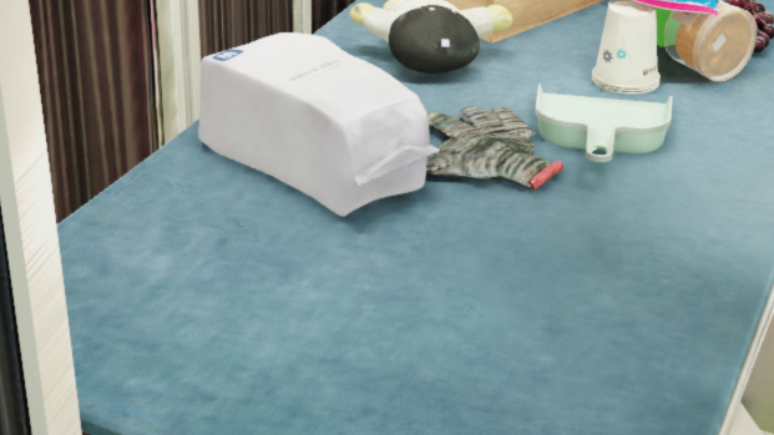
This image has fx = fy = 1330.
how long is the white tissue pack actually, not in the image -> 0.24 m
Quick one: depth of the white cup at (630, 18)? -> 1.40 m
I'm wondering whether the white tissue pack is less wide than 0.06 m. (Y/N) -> N
